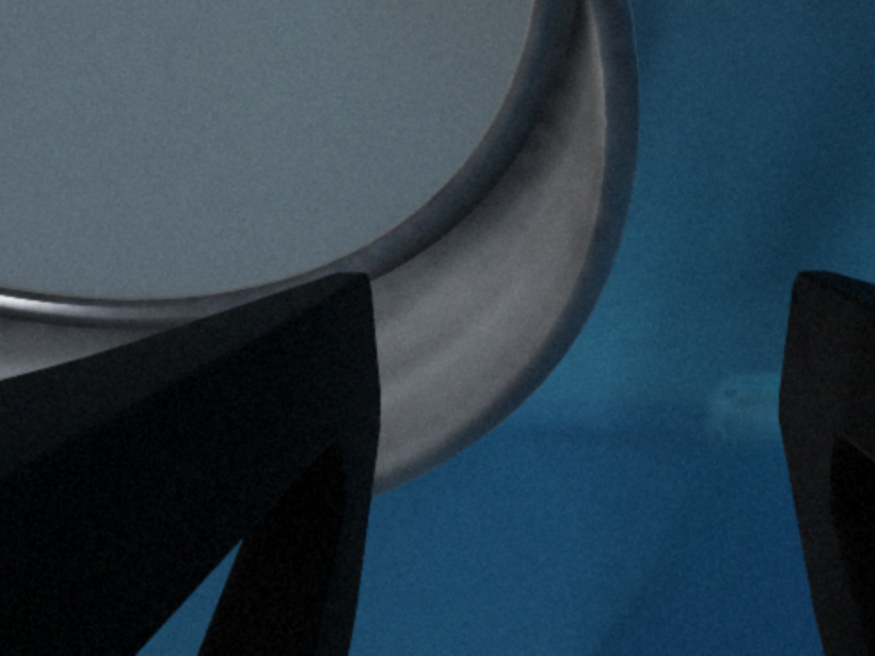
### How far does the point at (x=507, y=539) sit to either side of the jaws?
From here, 0.4 inches to the left.

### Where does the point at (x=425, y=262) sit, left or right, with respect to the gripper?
Left, judging by the image.

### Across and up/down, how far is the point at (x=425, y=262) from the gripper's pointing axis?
To line the gripper up with the point at (x=425, y=262) in its own frame, it should move 0.8 inches to the left and 0.9 inches down.

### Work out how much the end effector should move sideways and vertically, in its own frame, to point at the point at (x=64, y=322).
You'd move 3.2 inches to the left and 1.5 inches down.

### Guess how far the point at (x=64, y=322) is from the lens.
6.3 inches from the camera.

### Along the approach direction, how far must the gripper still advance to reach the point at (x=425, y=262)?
2.3 inches more.

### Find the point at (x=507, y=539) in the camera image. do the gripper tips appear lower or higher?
In the camera image, the gripper tips appear higher than the point at (x=507, y=539).

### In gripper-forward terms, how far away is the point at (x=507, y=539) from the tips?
It's 2.2 inches.

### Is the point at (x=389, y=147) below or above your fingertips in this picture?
The point at (x=389, y=147) appears above the fingertips in the picture.

